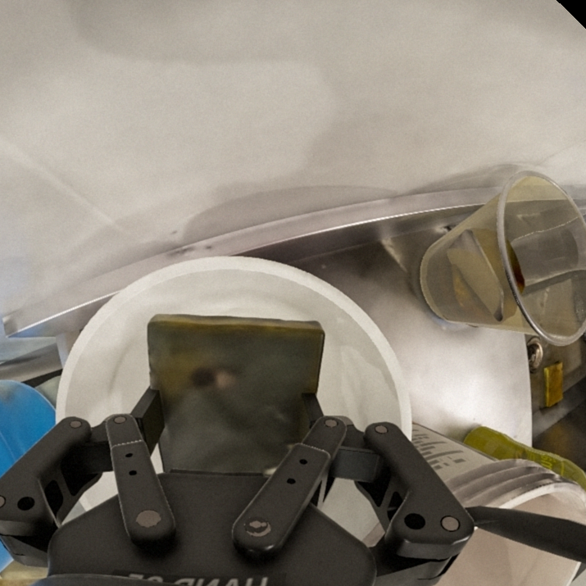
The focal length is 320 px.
From the camera, how far is the yellow sponge seen at (554, 387) (inches)?
=> 24.2
Camera distance of the translucent plastic container seen at (552, 268) (inches)?
=> 10.0
How far does the camera sit from the spot at (404, 355) (inches)?
=> 13.3
I'd like the distance from the camera to the spot at (547, 442). Give it in inches.
=> 20.9
Is it the case that the spot at (5, 144) is closer to the camera than the spot at (485, 497)? Reply YES or NO.
=> YES
